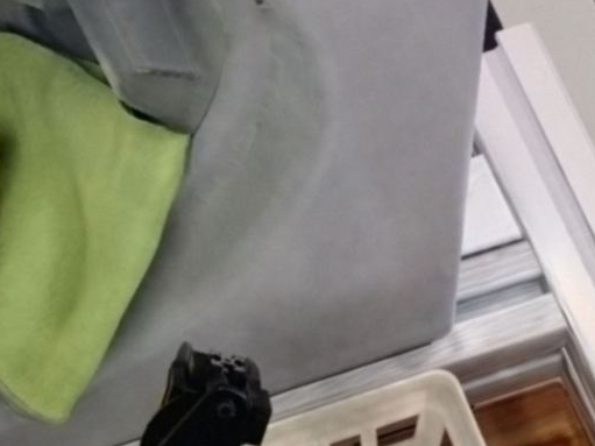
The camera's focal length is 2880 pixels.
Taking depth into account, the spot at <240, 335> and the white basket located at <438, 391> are 7.5 cm apart.
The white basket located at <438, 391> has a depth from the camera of 98.0 cm.
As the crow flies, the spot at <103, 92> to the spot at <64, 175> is 3.2 cm.
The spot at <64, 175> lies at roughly 93.1 cm from the camera.
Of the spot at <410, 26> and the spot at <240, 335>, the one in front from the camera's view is the spot at <410, 26>.
